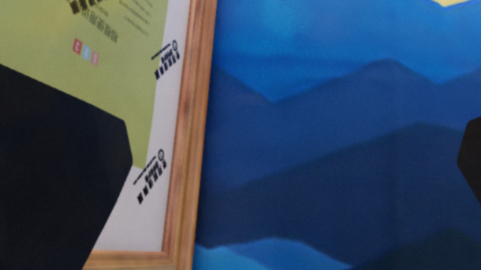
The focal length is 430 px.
gripper line-up move for the spot at (258, 234) - 13 millimetres to the left / 189 millimetres down
the spot at (176, 62) horizontal side vs hand - left
gripper advance to level with the spot at (176, 62) - 207 millimetres
